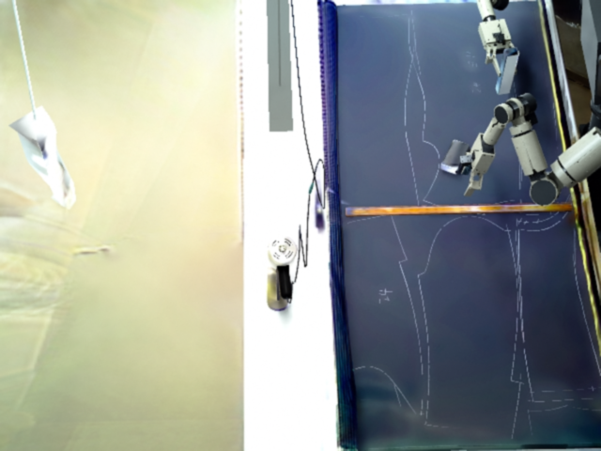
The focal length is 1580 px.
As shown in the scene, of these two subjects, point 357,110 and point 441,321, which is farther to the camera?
point 357,110

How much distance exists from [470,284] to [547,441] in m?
0.556

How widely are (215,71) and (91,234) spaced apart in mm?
763

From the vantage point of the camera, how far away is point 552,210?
4758 millimetres

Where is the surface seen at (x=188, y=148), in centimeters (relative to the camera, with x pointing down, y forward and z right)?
(-23.8, 493.6, -35.0)

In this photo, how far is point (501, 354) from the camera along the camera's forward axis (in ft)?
14.540

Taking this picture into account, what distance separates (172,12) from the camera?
5.328 m

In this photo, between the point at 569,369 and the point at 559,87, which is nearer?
the point at 569,369

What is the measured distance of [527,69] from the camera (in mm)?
5146

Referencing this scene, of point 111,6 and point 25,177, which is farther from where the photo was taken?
point 111,6

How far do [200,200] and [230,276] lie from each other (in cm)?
30.7

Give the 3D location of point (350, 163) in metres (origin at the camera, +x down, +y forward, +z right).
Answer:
(-0.193, 4.887, 0.155)

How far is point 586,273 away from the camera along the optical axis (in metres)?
4.600

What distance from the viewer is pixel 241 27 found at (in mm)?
5281

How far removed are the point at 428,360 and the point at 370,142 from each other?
834mm

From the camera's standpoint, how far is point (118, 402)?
4.342 m

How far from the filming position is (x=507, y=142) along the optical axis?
4.941m
